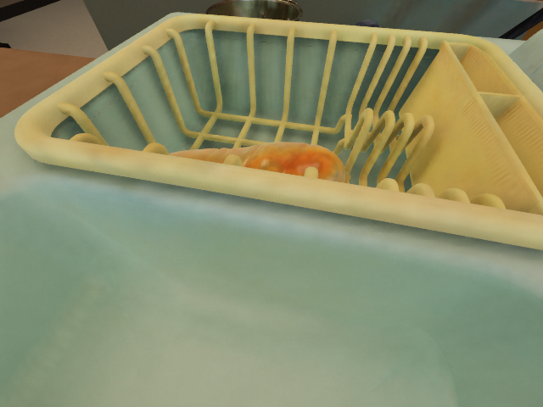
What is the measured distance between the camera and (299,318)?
3.55 inches

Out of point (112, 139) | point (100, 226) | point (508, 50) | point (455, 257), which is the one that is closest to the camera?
point (455, 257)

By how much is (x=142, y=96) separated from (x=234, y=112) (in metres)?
0.08

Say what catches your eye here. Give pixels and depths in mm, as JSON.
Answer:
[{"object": "yellow dish rack", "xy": [499, 177], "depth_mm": 71}]

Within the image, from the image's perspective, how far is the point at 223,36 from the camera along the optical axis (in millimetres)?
151

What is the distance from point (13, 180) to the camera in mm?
71

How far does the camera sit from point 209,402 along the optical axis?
82mm

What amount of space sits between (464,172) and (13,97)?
490 millimetres

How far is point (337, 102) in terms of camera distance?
6.53 inches

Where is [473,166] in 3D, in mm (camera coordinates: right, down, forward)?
(71, -13, 81)

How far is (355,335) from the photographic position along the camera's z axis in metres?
0.09

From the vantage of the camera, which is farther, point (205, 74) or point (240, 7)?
point (240, 7)

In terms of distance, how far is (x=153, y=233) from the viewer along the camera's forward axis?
0.257 ft

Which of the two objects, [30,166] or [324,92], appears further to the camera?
[324,92]

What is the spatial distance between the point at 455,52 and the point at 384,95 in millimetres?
37

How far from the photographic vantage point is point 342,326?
0.09m

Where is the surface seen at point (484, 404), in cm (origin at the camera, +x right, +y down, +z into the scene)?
(6.6, 6.2, 7.2)

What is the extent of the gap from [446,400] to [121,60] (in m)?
0.19
